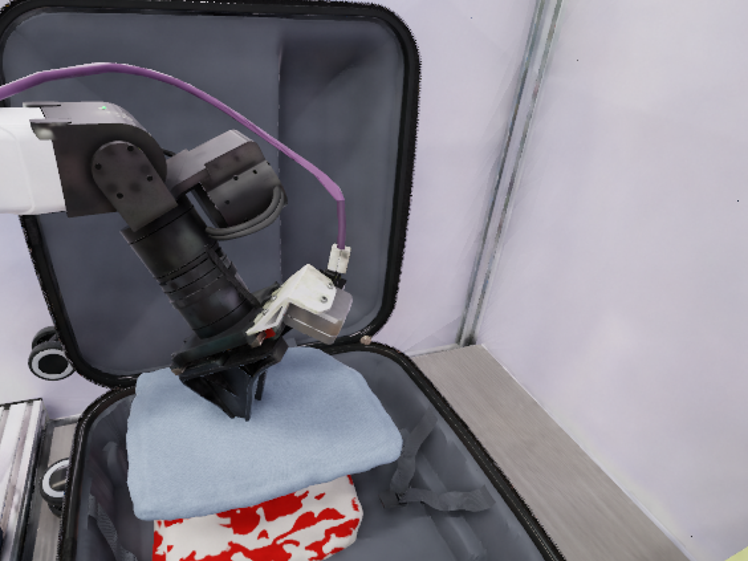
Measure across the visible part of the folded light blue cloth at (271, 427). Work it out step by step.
Actual size ≈ 24.7 cm
Edge pixels: (127, 451), (384, 409)
Size in the image = √((384 - 127)² + (451 - 409)²) = 260 px
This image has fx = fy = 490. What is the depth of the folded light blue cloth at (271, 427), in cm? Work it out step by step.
Distance = focal length · actual size / size in the image = 490 · 24.7 / 260 = 46.5 cm
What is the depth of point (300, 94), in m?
0.565
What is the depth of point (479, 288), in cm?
85.5
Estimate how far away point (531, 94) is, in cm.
68.3
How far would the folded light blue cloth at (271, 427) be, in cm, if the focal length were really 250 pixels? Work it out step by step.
Distance = focal length · actual size / size in the image = 250 · 24.7 / 260 = 23.8 cm
